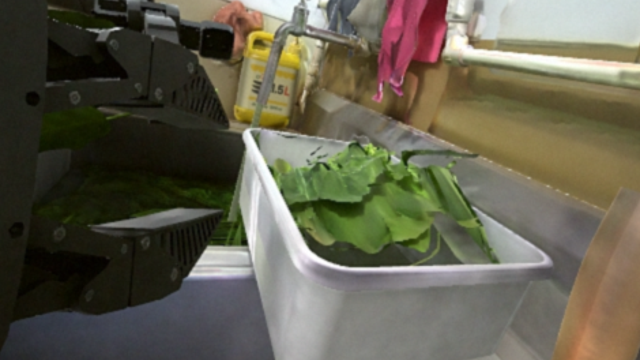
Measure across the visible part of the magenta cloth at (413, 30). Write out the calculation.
Real span ≈ 9.1 cm
Edge pixels: (384, 26), (443, 36)
Span in pixels = √((443 - 384)² + (36 - 26)²) = 60 px
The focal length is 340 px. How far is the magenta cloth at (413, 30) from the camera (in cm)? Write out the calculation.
Distance from the camera = focal length × real span / span in pixels = 340 × 9.1 / 60 = 51.6 cm
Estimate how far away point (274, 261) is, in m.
0.251
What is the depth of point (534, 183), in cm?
33.8
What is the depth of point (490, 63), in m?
0.381
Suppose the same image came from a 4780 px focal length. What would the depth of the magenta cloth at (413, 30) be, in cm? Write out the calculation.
Distance from the camera = focal length × real span / span in pixels = 4780 × 9.1 / 60 = 725.0 cm
